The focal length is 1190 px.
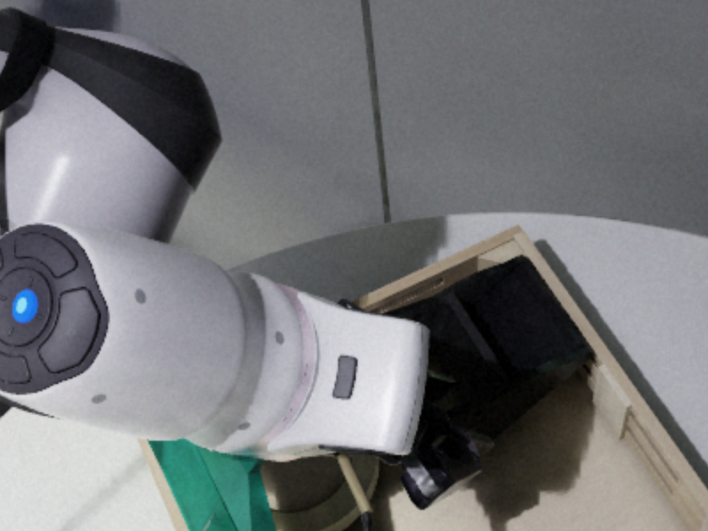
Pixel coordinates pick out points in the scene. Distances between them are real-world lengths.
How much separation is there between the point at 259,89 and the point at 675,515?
84.3 centimetres

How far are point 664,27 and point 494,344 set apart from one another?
48.2 centimetres

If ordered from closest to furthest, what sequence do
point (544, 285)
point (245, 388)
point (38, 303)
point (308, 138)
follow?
point (38, 303), point (245, 388), point (544, 285), point (308, 138)

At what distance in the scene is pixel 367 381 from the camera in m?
0.558

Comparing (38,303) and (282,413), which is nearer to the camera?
(38,303)

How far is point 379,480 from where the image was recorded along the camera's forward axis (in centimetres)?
79.5

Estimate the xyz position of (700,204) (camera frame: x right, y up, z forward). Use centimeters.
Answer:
(39.5, 7.0, 133.8)

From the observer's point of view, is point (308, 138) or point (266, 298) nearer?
point (266, 298)

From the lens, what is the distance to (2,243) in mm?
494

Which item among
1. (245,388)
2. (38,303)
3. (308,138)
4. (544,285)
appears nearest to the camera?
(38,303)

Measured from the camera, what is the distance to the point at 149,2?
4.526 ft

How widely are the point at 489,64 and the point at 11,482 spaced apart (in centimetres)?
68.9

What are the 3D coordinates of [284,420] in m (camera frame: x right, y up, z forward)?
(-0.033, -0.073, 0.561)

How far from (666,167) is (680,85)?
133 mm

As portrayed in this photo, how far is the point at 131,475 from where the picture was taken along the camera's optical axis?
0.816m

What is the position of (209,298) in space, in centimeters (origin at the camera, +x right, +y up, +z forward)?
(-6.2, -1.4, 51.3)

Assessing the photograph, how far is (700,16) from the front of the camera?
111.2cm

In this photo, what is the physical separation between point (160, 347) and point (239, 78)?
3.248 feet

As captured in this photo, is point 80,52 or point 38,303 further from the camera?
point 80,52

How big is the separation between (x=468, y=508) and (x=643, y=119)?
61.8cm

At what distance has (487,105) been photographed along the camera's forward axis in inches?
52.09

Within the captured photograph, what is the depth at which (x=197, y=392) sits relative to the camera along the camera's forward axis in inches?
20.02

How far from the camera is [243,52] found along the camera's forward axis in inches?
54.94
